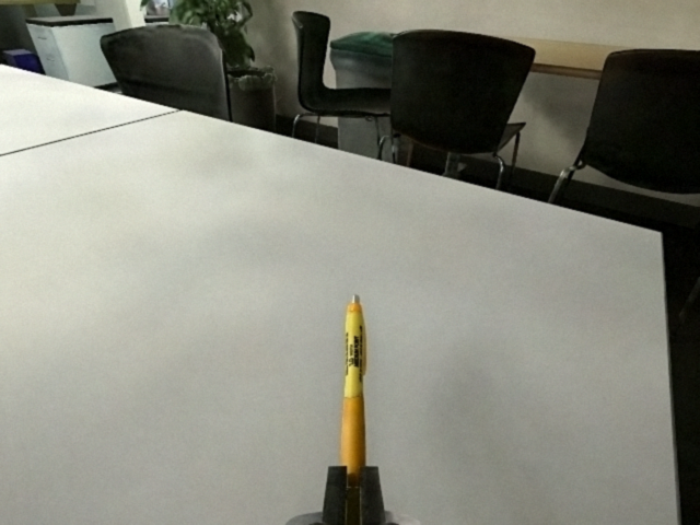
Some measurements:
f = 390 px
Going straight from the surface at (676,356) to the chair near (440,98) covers 112.4cm.
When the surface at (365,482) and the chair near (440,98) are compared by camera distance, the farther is the chair near (440,98).
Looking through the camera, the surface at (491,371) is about 25.5cm away.
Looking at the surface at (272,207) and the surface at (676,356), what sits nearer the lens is the surface at (272,207).
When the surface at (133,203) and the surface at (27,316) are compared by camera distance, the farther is the surface at (133,203).
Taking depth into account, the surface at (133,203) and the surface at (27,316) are 17.6cm apart.
